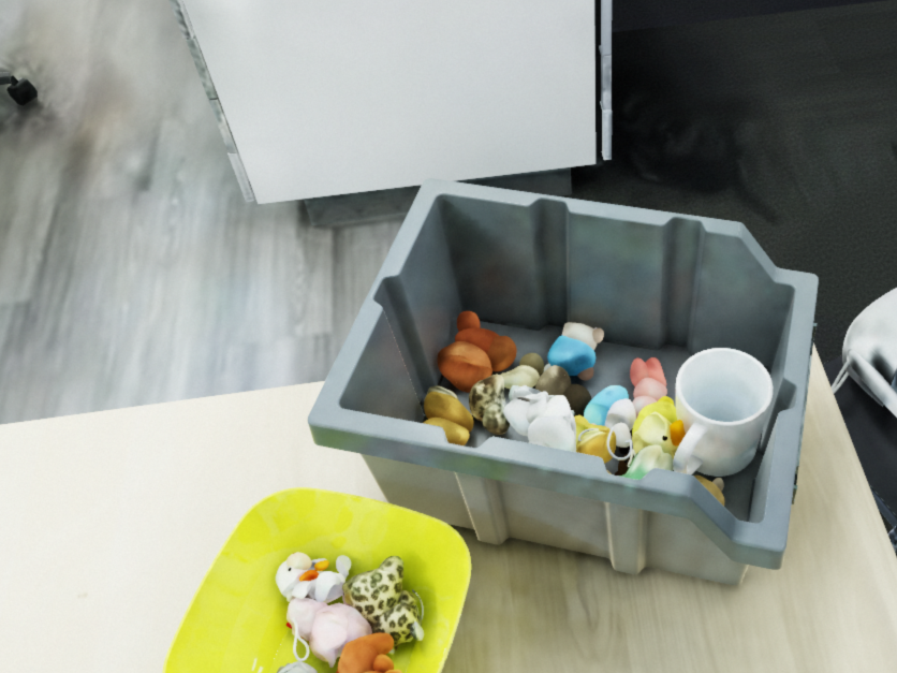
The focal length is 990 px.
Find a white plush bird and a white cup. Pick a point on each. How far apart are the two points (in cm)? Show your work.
White plush bird: at (290, 580), depth ≈ 78.1 cm
White cup: at (730, 381), depth ≈ 86.7 cm
Difference in the image plane ≈ 39.2 cm
Depth difference = 86.7 - 78.1 = 8.6 cm
Total distance = √(difference in the image plane² + depth difference²) = √(39.2² + 8.6²) = 40.1 cm
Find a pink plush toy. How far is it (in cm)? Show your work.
Location: (340, 622)
Edge pixels: (323, 660), (332, 604)
Span in pixels = √((332 - 323)² + (660 - 604)²) = 57 px
Actual span ≈ 4.3 cm
Depth = focal length · actual span / span in pixels = 990 · 4.3 / 57 = 74.7 cm
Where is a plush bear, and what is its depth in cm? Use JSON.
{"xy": [571, 357], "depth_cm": 91.0}
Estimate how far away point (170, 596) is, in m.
0.83
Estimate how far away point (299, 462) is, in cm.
90.6
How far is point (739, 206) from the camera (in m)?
2.35
